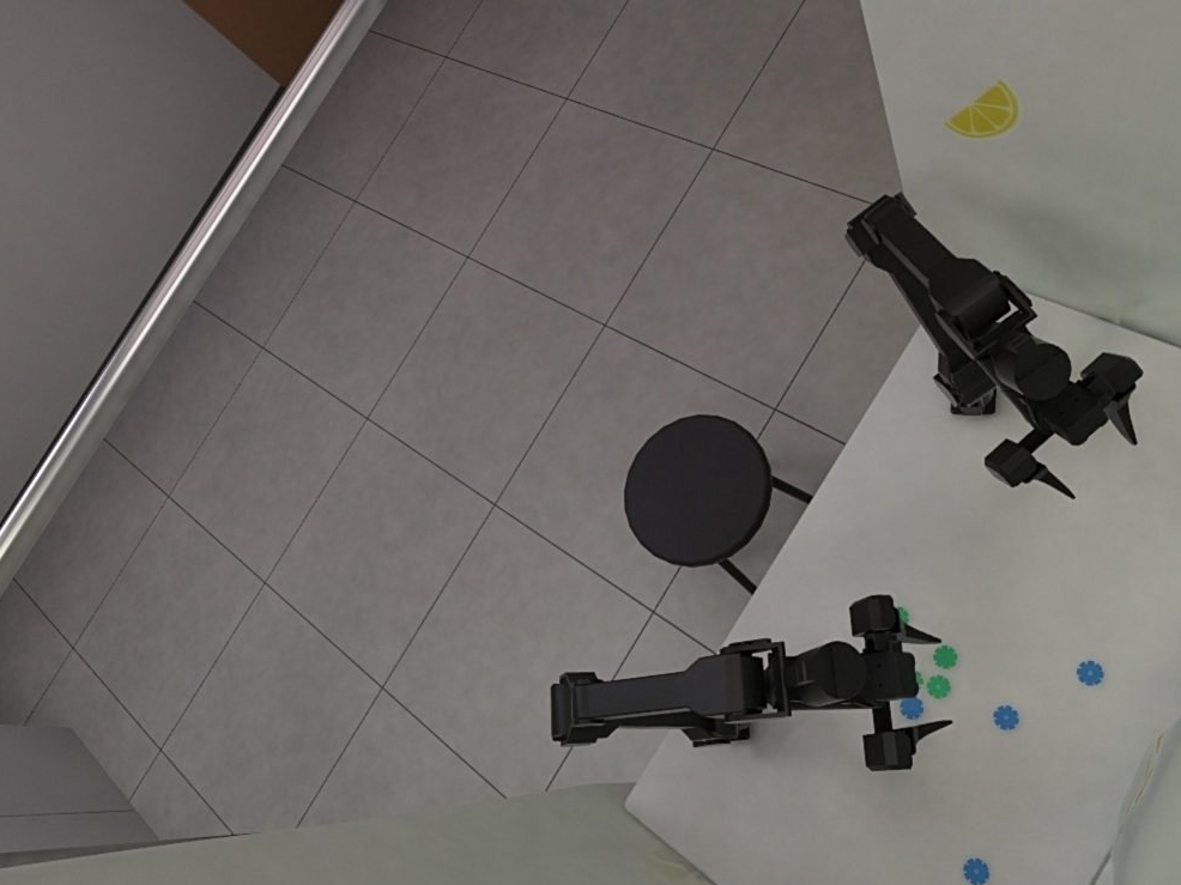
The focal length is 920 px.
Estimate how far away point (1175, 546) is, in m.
1.236
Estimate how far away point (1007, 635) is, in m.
1.286
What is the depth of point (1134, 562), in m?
1.250
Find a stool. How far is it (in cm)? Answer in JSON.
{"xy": [702, 507], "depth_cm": 183.6}
